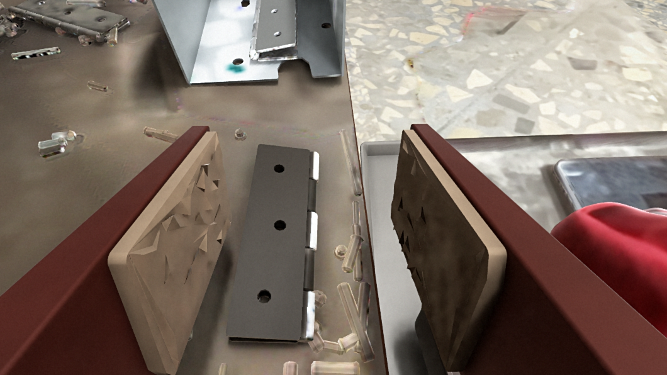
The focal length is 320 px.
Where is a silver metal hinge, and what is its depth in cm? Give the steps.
Position in the image: (270, 2)
Opposite edges: (253, 19), (297, 19)
Size in pixels = 297 - 253 = 44 px
Physical size ≈ 2.0 cm
Distance from the camera = focal length × physical size / size in pixels = 320 × 2.0 / 44 = 14.5 cm
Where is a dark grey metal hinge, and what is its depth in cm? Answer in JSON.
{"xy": [284, 188], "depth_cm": 9.7}
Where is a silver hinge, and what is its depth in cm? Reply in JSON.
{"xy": [73, 19], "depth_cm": 15.4}
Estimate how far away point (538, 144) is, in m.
0.33
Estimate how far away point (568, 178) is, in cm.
30.2
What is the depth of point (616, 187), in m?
0.30
